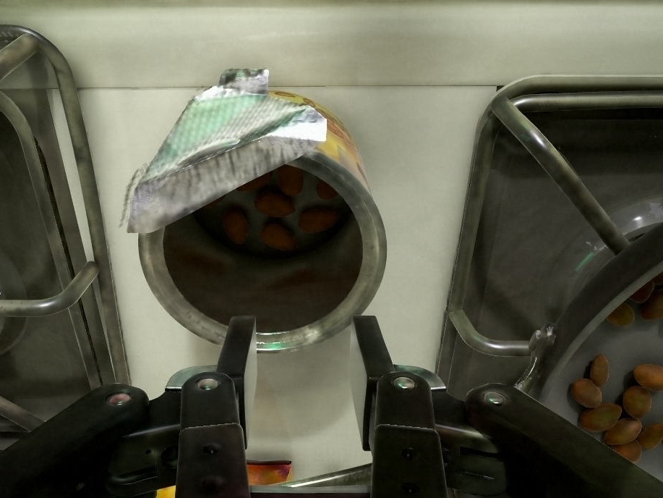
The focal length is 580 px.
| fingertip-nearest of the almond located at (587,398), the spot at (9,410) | the almond located at (587,398) |
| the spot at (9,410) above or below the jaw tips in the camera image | below |
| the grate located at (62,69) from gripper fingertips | 14.7 cm |
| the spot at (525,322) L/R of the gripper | right |
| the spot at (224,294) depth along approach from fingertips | 6.7 cm |
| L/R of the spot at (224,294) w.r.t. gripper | left |
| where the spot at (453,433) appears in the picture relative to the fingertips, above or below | below |
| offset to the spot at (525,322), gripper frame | right: 12.6 cm, down: 5.2 cm, forward: 13.4 cm |
